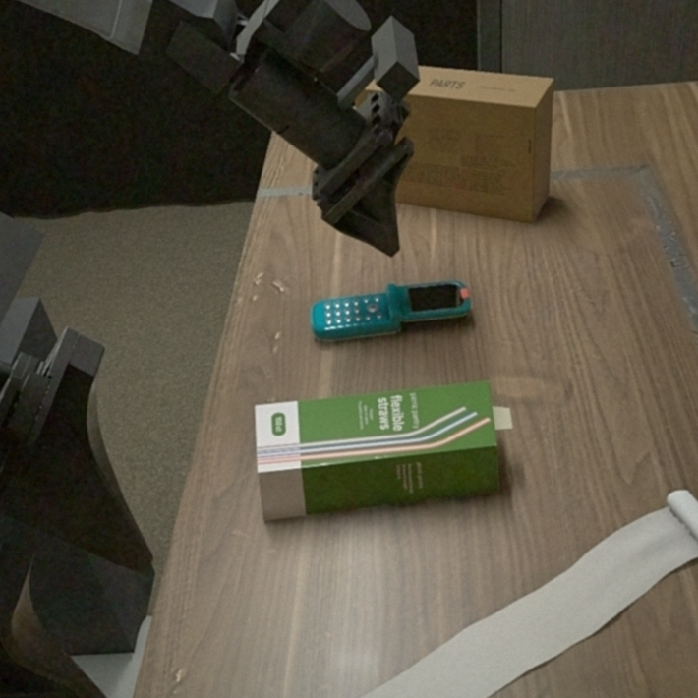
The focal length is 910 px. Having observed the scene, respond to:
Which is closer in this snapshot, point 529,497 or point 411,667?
point 411,667

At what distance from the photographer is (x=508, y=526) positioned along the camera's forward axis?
0.70 meters

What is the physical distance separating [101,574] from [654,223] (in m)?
0.77

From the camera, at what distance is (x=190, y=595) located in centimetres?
68.3

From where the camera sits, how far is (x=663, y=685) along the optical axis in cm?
59.0

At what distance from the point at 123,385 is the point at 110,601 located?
3.553 ft

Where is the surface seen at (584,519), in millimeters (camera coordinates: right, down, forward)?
(180, 130, 696)

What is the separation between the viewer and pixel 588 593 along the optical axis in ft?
2.12

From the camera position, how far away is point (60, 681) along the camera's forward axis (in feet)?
1.08

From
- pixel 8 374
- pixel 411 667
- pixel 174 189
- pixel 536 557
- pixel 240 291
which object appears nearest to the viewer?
pixel 8 374

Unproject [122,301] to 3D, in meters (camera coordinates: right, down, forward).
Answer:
(-0.607, -0.128, 2.438)

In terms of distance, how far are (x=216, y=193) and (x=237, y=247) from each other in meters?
0.24

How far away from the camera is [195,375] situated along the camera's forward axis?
2179mm

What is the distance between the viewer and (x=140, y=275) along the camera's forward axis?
2519 mm

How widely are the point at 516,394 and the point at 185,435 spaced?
1336 mm

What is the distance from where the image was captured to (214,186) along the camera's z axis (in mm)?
2703

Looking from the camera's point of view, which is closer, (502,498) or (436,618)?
(436,618)
